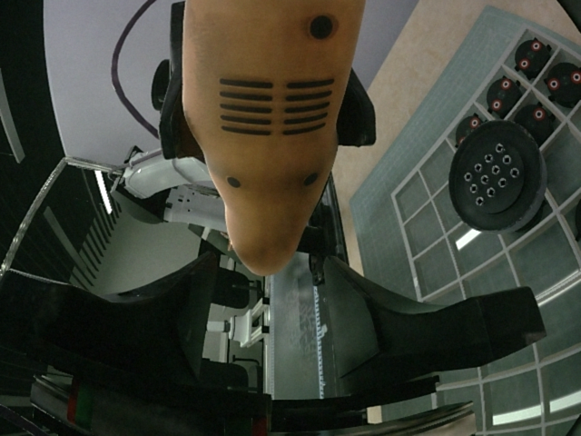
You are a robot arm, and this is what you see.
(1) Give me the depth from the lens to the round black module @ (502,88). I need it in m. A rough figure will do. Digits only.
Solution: 0.18
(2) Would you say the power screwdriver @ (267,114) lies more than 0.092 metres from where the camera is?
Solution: no
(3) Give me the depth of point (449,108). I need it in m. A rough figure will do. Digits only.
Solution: 0.28
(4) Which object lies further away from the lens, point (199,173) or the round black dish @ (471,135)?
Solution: point (199,173)
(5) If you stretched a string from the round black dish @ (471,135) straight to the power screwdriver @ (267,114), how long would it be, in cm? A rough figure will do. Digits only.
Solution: 26
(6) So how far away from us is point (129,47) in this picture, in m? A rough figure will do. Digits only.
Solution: 0.45
